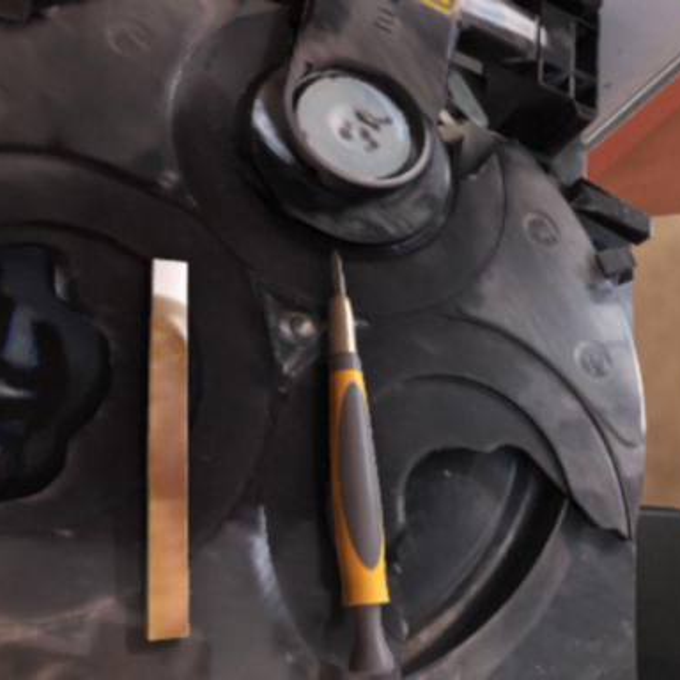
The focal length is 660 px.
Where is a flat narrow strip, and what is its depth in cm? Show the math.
Pixel: (163, 409)
Edges: (166, 260), (166, 639)
Apparent size = 639 - 260 = 379 px
Physical size ≈ 9.5 cm
Depth = focal length × physical size / apparent size = 660 × 9.5 / 379 = 16.5 cm
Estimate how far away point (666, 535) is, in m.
1.001
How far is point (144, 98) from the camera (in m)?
0.203
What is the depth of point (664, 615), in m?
0.960
